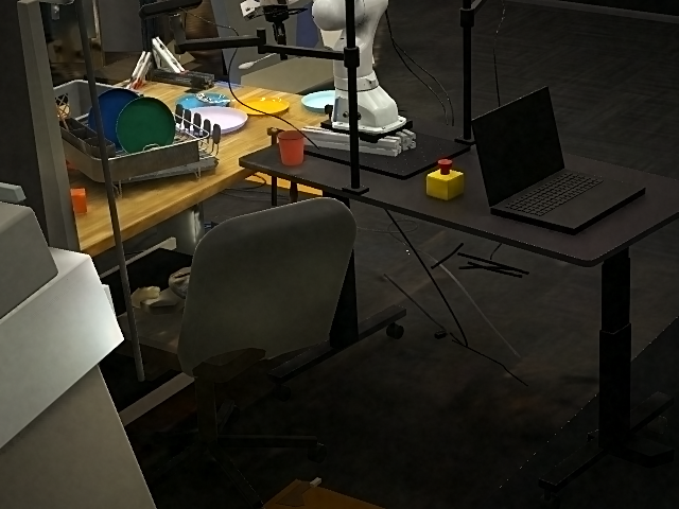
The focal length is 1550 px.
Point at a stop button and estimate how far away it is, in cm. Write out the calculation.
Location: (446, 179)
Edge pixels: (445, 159), (445, 200)
Apparent span = 200 - 159 = 41 px
Physical span ~ 10.8 cm
Depth = focal length * physical span / apparent span = 1550 * 10.8 / 41 = 408.3 cm
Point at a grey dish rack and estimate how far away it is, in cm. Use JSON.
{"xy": [137, 163], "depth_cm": 428.0}
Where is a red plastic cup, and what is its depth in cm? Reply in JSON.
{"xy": [295, 156], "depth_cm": 432.9}
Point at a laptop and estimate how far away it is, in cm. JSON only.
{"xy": [527, 144], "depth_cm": 406.5}
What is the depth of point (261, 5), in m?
4.631
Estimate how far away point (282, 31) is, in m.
4.655
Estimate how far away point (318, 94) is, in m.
5.063
